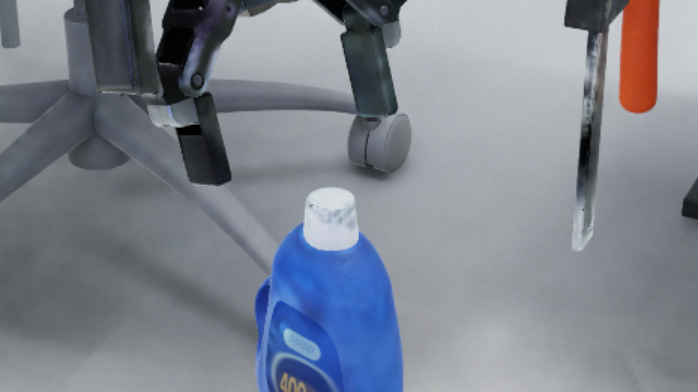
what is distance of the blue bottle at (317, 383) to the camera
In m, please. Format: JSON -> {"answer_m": 0.73}
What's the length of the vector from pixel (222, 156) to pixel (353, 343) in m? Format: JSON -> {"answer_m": 0.10}
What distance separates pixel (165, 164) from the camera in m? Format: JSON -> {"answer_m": 1.69}
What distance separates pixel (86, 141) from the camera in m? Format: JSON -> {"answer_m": 1.77}
